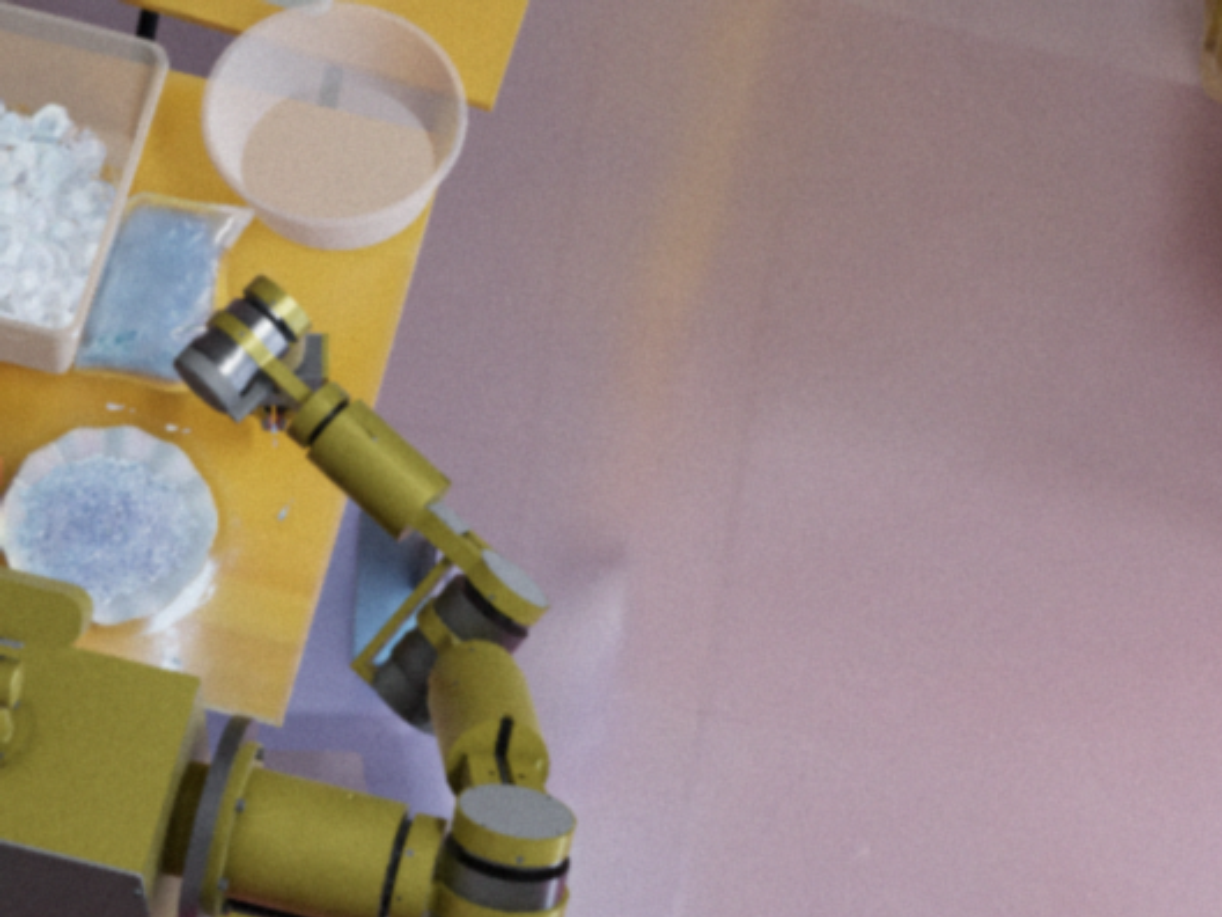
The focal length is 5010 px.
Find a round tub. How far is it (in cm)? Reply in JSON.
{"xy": [355, 172], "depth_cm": 463.7}
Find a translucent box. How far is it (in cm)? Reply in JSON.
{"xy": [89, 61], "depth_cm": 455.0}
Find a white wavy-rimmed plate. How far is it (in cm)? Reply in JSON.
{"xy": [63, 455], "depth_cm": 450.0}
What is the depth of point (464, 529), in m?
4.102
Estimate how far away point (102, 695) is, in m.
3.776
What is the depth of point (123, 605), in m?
4.450
